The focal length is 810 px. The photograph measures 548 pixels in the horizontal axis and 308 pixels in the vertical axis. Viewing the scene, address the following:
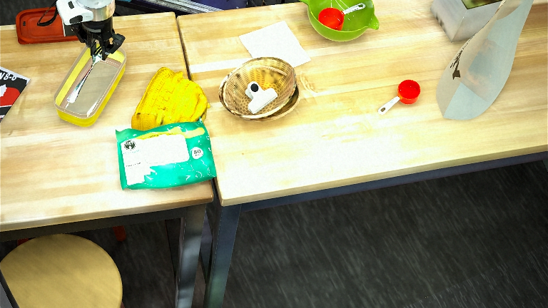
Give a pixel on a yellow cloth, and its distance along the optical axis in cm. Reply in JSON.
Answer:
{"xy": [162, 96], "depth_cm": 206.5}

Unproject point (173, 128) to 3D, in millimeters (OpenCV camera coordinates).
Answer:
(-251, -63, 2025)

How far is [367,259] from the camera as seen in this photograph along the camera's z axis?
9.957 ft

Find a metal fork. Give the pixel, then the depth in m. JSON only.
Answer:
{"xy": [95, 58], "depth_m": 2.034}

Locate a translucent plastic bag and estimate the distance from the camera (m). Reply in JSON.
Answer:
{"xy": [484, 73], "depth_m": 2.025}

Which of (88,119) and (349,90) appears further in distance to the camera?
(349,90)

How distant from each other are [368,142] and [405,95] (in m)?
0.192

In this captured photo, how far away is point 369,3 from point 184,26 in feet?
1.726

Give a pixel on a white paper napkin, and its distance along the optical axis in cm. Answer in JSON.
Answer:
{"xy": [276, 33], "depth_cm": 228.2}

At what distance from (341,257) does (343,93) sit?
99.0 centimetres

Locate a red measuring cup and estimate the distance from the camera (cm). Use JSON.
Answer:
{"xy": [332, 19], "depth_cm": 230.9}

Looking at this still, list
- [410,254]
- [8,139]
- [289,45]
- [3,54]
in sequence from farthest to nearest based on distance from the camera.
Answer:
[410,254]
[289,45]
[3,54]
[8,139]

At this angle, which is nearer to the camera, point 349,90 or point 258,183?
point 258,183

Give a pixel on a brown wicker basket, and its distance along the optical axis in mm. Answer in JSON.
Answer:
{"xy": [236, 78], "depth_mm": 2116}

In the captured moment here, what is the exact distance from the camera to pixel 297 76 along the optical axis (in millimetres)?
2217

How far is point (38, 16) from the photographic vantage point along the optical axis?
2.205m

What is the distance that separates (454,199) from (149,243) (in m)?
1.210

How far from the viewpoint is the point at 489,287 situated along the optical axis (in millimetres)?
3036

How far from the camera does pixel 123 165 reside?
6.434 feet

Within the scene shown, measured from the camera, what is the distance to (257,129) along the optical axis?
211.1cm

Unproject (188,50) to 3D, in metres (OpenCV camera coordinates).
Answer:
(-0.234, -0.283, 2.216)

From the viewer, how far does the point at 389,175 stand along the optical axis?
2121 mm

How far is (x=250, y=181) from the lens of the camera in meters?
2.028
